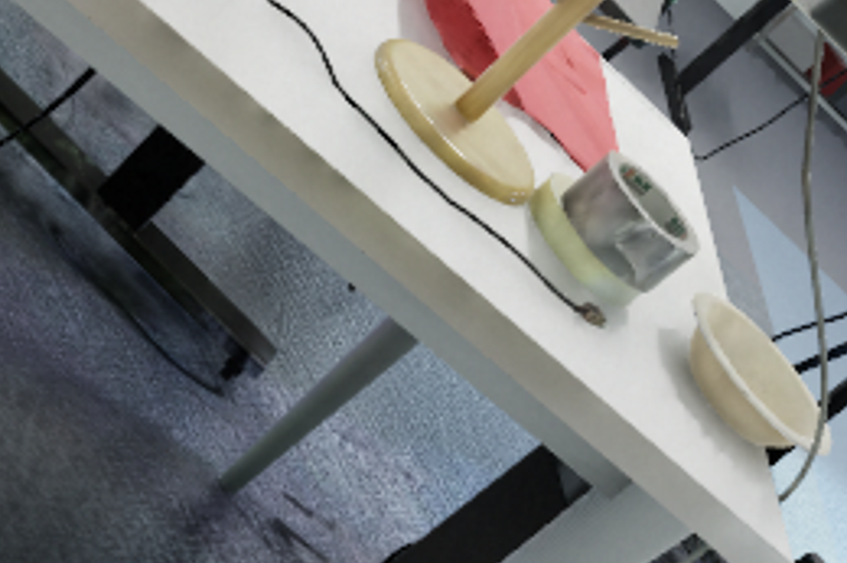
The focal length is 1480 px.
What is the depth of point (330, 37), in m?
1.086
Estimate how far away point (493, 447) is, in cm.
258.8
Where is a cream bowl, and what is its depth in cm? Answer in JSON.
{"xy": [747, 405], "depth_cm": 112.9}
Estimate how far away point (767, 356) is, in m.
1.241
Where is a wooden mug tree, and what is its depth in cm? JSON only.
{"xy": [421, 86], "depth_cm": 111.7}
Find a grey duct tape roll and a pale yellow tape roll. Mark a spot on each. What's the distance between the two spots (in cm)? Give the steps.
Grey duct tape roll: pixel (630, 235), depth ≈ 109.3 cm
Pale yellow tape roll: pixel (620, 294), depth ≈ 113.6 cm
Offset across the image ≈ 4.3 cm
Depth offset = 113.6 − 109.3 = 4.3 cm
Total distance = √(offset across the image² + depth offset²) = √(4.3² + 4.3²) = 6.1 cm
